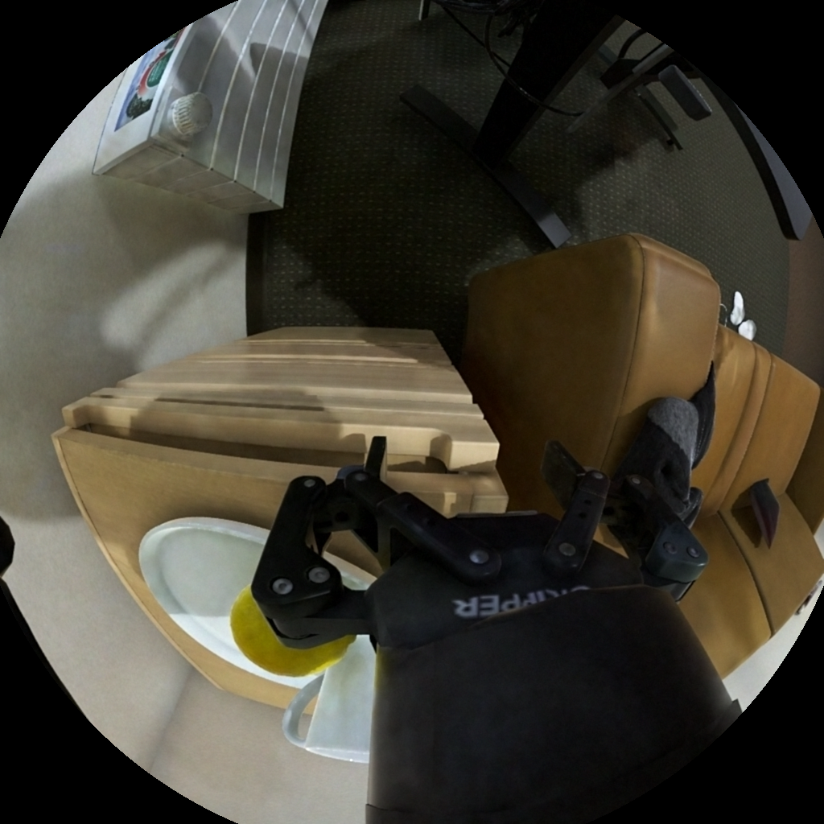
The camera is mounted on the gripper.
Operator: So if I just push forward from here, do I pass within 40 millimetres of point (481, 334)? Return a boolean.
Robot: False
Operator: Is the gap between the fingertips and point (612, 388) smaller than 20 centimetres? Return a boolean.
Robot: True
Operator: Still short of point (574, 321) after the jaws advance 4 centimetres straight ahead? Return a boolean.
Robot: True
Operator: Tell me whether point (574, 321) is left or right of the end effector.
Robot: right
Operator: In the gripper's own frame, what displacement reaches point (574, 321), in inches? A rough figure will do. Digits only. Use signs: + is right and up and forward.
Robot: (4, 3, 3)
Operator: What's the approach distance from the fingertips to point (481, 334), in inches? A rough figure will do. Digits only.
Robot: 17
